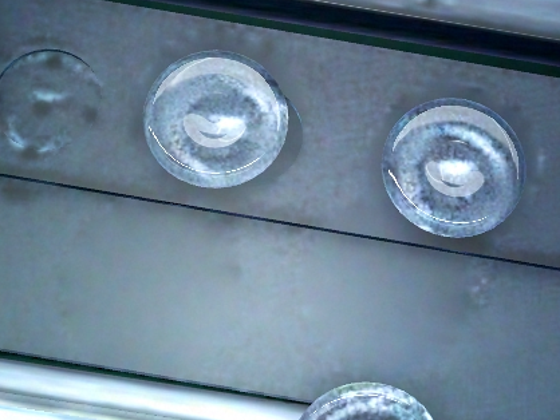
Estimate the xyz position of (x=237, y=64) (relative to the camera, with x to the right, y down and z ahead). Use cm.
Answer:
(-1.1, -3.8, 24.9)

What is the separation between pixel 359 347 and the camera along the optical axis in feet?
0.791

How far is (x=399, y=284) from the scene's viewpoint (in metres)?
0.246

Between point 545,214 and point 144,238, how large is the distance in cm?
10.7

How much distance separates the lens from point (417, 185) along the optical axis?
9.52 inches

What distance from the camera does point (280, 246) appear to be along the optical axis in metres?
0.248

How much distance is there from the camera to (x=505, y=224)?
248mm

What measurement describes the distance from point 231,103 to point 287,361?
0.069 m

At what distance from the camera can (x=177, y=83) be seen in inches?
9.73

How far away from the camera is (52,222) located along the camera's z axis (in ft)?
0.812

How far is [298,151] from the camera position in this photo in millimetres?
253

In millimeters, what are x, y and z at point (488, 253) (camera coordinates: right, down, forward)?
(55, 11, 245)

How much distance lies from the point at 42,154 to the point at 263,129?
59 mm

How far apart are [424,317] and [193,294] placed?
6.0 centimetres

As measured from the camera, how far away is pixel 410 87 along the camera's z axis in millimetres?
257

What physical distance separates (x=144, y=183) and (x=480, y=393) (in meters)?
0.103

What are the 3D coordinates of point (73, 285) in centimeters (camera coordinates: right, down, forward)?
(-5.4, 2.0, 24.3)

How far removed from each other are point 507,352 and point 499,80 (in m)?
0.075
